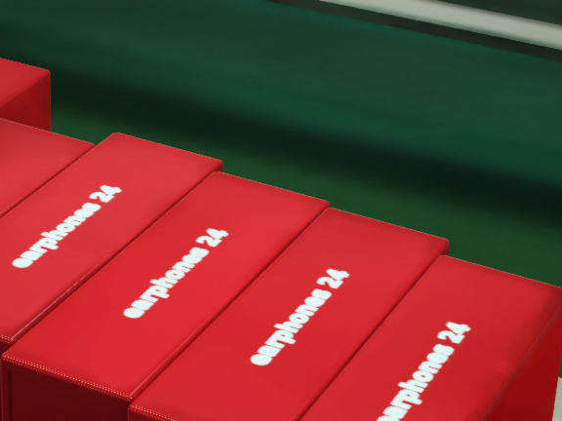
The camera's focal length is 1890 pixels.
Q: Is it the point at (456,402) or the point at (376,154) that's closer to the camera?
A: The point at (456,402).
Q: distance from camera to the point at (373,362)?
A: Roughly 50.1 centimeters.
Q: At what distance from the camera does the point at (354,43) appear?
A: Roughly 117.6 centimeters.
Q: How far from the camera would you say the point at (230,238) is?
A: Roughly 55.5 centimeters.
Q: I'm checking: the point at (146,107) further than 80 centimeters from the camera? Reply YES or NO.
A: YES.
